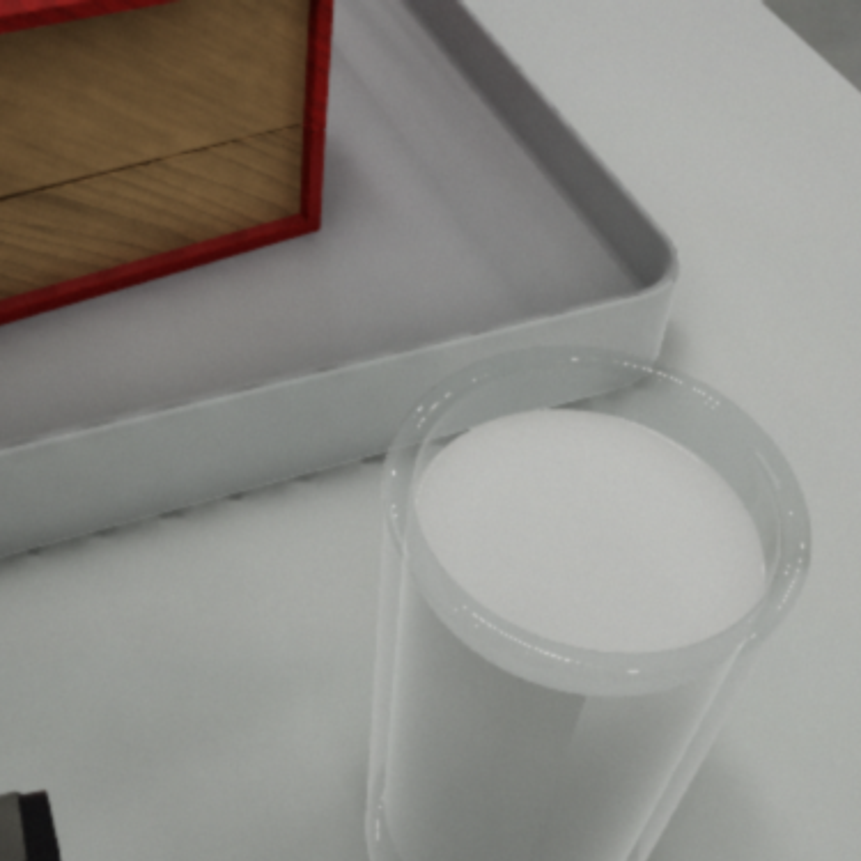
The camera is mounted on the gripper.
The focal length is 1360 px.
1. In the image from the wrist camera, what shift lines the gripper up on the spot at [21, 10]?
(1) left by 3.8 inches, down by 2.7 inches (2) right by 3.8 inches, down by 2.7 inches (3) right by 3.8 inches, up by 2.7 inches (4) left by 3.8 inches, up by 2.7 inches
(4) left by 3.8 inches, up by 2.7 inches
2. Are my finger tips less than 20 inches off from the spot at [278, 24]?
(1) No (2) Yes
(2) Yes
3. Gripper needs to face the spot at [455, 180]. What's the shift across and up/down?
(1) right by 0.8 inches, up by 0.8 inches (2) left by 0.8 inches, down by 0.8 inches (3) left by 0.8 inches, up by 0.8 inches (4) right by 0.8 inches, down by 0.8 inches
(3) left by 0.8 inches, up by 0.8 inches
